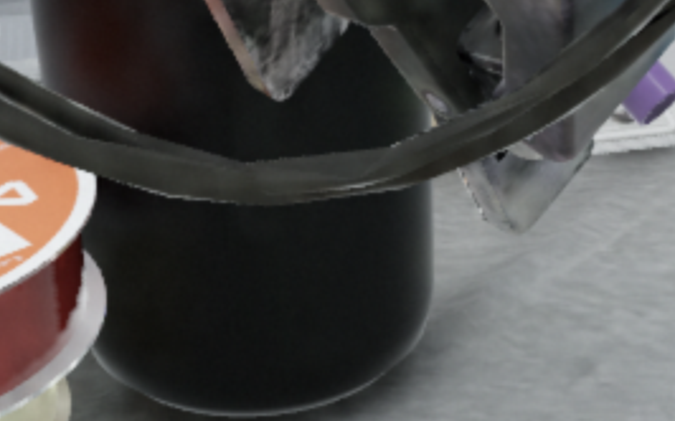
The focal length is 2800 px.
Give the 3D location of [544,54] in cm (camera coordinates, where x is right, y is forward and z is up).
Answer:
(2.7, 36.7, 2.1)

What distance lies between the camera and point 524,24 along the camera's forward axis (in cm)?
36.3

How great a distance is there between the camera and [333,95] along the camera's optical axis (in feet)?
1.78

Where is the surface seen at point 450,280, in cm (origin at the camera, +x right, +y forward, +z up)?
(2.5, 63.1, -1.6)

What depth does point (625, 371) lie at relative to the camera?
59.1cm

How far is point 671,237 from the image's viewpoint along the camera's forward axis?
2.112ft

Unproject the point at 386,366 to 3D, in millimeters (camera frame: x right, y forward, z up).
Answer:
(10, 583, -32)

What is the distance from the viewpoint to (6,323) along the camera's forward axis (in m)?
0.51

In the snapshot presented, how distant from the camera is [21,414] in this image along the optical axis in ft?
1.74

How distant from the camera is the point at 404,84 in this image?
559 millimetres

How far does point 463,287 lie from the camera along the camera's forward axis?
62.5 centimetres

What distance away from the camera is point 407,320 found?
1.910 ft
